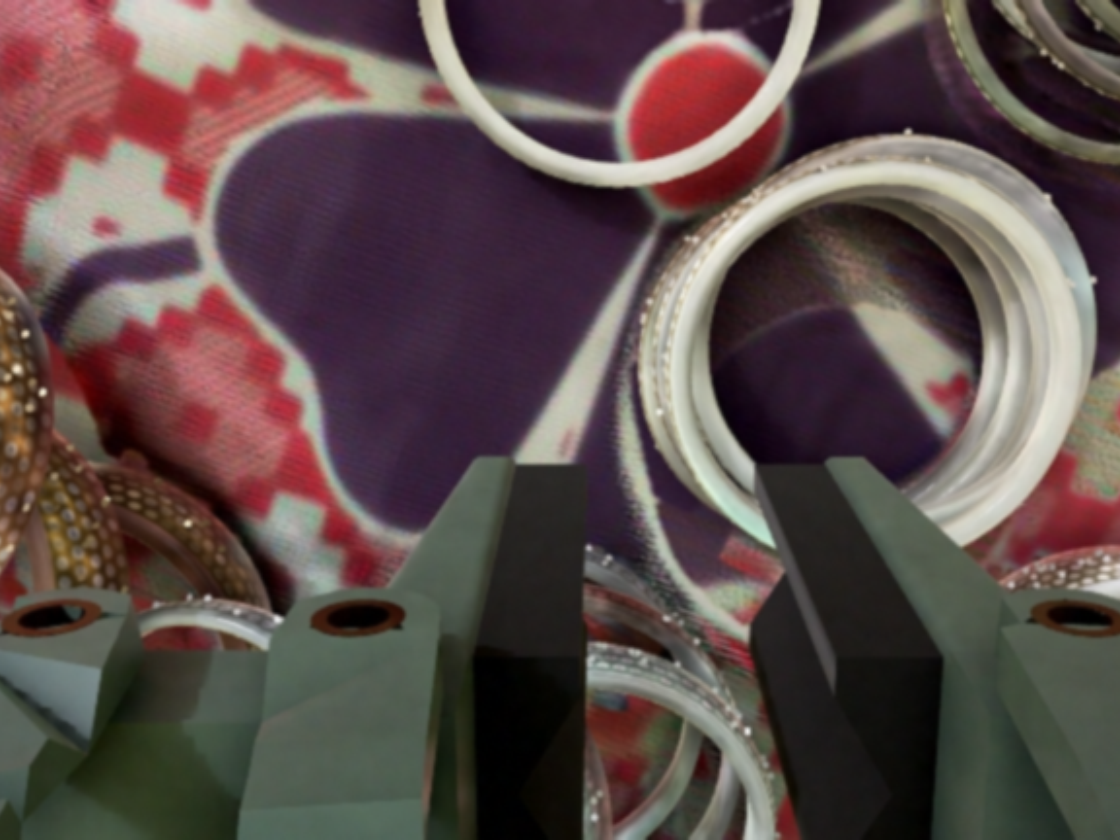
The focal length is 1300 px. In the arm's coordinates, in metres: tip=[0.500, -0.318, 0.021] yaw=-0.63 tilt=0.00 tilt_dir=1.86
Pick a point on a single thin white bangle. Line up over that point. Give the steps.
Single thin white bangle: at (564, 162)
Spot straight below the gripper: (645, 391)
Error right in the image ≈ -0.014 m
Error up in the image ≈ 0.038 m
Image right, in the arm's axes = (cos(yaw), sin(yaw)) = (cos(-0.63), sin(-0.63)) = (0.808, -0.589)
Image up, in the arm's axes = (-sin(yaw), cos(yaw)) = (0.589, 0.808)
Move = error right × image right + error up × image up = -0.014 × (0.808, -0.589) + 0.038 × (0.589, 0.808) = (0.011, 0.039) m
New position = tip + move = (0.500, -0.318) + (0.011, 0.039) = (0.511, -0.279) m
Distance to move = √(0.011² + 0.039²) = 0.041 m
Lined up before moving (within 0.02 m)? 0.041 ≥ 0.02, so no
